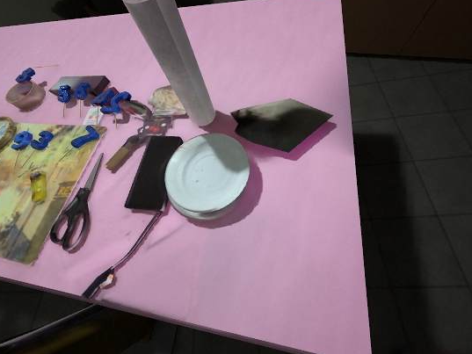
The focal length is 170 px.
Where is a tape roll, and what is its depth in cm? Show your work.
Location: (34, 92)
Edges: (15, 106), (36, 84)
Size in the image = sqrt((36 - 15)^2 + (106 - 84)^2) = 30 px
True size ≈ 8.4 cm
Distance from the camera = focal length * true size / size in the image = 170 * 8.4 / 30 = 47.6 cm
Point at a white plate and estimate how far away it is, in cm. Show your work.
Location: (203, 174)
Edges: (176, 203), (238, 142)
Size in the image = sqrt((238 - 176)^2 + (203 - 142)^2) = 87 px
True size ≈ 15.7 cm
Distance from the camera = focal length * true size / size in the image = 170 * 15.7 / 87 = 30.7 cm
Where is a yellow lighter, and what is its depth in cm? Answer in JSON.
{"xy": [38, 188], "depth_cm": 37.7}
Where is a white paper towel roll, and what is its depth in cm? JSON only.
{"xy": [174, 55], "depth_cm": 24.7}
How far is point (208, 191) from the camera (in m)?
0.308
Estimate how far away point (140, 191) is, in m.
0.335
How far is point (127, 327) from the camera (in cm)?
73.8
